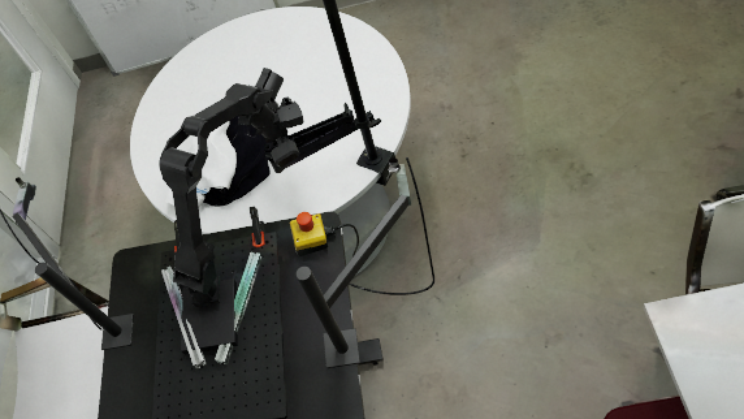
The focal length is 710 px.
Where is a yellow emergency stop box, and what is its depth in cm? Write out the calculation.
Pixel: (314, 241)
Endpoints: (292, 239), (334, 228)
Size in pixels = √((334 - 292)² + (239 - 228)²) = 43 px
Real size ≈ 10.8 cm
Distance = focal length · real size / size in pixels = 710 · 10.8 / 43 = 178.3 cm
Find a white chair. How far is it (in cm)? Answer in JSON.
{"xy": [52, 385], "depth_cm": 217.6}
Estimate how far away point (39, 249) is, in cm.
164.6
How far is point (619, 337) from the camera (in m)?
2.271
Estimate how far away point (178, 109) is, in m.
2.294
